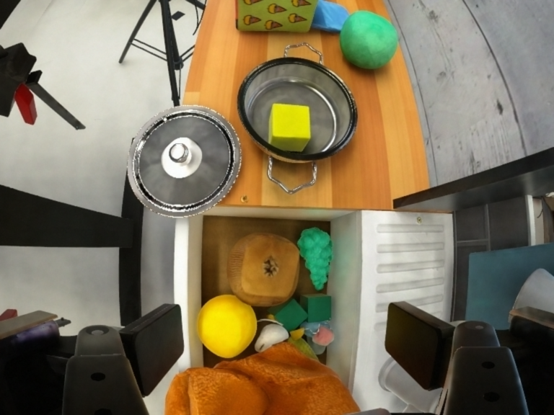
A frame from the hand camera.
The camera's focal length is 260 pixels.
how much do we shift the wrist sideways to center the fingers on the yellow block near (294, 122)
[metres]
Right by 0.010 m.

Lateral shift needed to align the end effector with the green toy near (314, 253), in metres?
Right by 0.037 m.

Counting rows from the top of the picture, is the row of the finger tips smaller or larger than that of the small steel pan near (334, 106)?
Larger.

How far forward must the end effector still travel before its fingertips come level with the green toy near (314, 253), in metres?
0.171 m.

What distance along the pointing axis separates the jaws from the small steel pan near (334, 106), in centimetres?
10.7 cm.

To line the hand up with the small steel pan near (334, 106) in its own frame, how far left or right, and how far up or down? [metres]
Right by 0.051 m, up by 0.159 m.

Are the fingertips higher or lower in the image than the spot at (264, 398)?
Higher.

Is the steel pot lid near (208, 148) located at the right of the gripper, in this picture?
Nope.

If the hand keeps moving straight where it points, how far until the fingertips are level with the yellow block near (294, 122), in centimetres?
7.1 cm.

